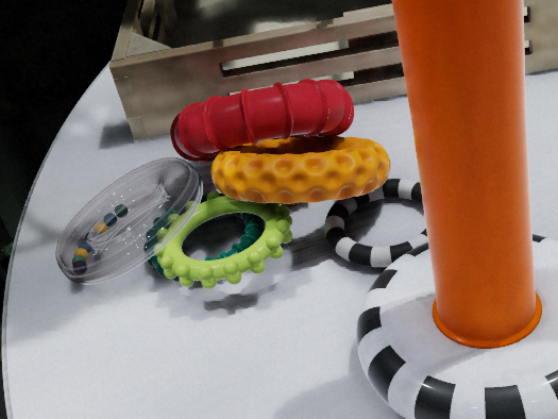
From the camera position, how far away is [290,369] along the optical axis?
1.362ft

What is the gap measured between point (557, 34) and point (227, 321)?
248 mm

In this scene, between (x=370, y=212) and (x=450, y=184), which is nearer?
(x=450, y=184)

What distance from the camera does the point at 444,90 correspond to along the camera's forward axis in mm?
304

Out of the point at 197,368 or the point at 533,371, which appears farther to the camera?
the point at 197,368

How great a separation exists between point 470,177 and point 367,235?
0.504ft

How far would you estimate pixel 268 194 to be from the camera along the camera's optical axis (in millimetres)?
442

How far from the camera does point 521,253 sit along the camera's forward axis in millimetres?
350

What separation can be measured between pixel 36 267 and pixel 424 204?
0.24 meters

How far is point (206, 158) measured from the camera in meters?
0.50

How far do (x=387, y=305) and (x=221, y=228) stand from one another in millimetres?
132

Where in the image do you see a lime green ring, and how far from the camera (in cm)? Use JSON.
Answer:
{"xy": [223, 268], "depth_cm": 43.6}

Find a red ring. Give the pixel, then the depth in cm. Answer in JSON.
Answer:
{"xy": [229, 113], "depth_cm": 46.1}

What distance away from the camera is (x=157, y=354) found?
438mm

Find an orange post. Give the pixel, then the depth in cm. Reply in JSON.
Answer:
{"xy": [509, 334], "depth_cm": 37.0}

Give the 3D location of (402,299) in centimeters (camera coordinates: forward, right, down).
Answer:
(39.7, 5.0, 3.7)

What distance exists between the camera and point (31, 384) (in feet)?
1.44

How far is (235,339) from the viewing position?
0.43 m

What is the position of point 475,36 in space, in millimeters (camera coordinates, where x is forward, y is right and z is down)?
(289, 59, -51)

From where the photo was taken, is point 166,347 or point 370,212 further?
point 370,212

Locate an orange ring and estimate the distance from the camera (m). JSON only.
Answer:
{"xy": [275, 171], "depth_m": 0.439}

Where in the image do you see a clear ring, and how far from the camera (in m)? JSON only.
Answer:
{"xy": [132, 239], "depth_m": 0.441}
